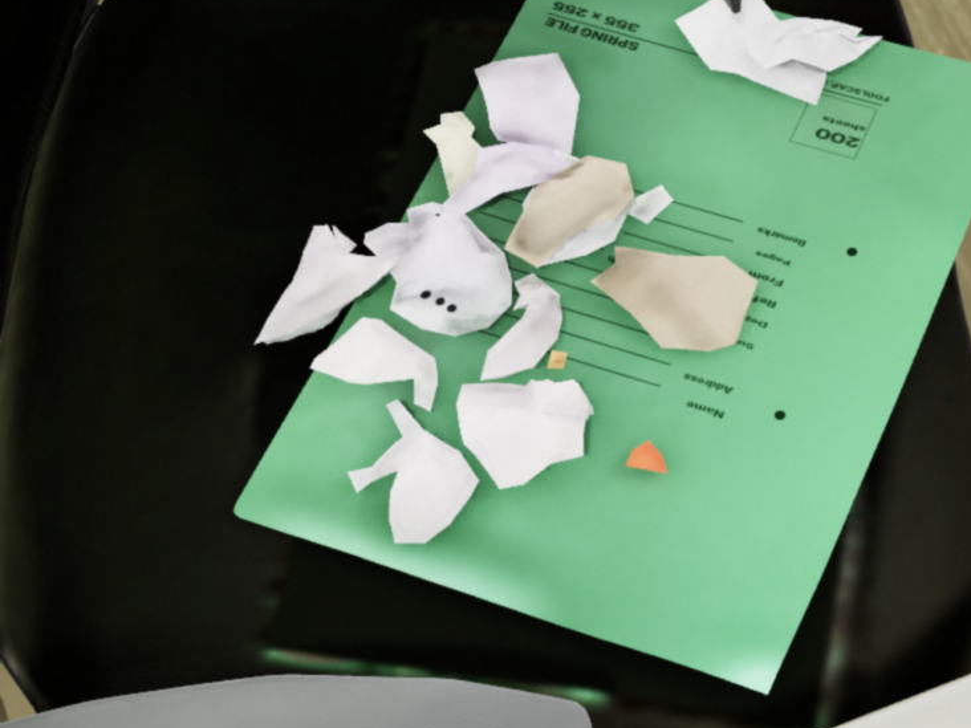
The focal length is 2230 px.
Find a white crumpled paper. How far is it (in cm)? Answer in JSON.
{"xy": [801, 36], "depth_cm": 108.7}
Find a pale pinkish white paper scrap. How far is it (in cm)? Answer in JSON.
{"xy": [533, 93], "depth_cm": 109.4}
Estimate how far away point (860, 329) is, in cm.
101.4
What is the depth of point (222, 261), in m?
1.073
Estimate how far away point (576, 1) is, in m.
1.146
